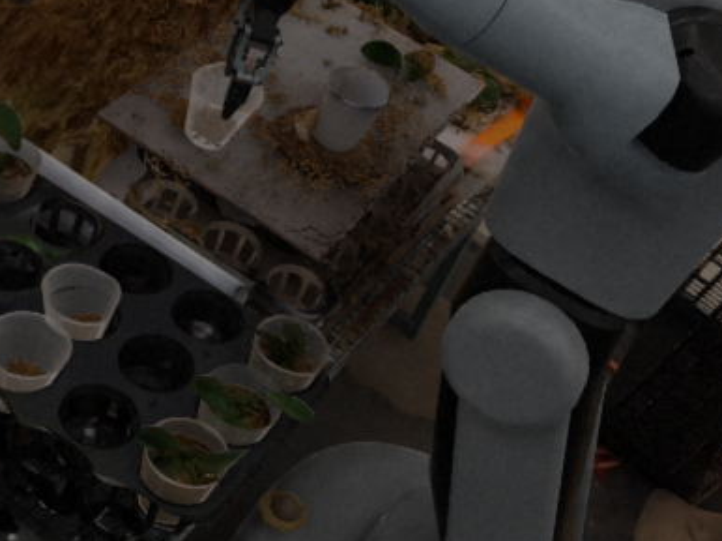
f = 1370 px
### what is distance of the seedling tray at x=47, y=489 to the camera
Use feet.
4.0 ft

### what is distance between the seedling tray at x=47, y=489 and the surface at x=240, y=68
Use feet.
1.4 ft

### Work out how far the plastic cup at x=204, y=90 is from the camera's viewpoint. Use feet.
4.7 ft

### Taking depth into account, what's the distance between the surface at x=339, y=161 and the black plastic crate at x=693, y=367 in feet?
3.0 ft

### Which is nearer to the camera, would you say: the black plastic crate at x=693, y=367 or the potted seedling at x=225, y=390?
The potted seedling

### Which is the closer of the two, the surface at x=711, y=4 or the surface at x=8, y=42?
The surface at x=711, y=4

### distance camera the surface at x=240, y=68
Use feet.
4.4 ft

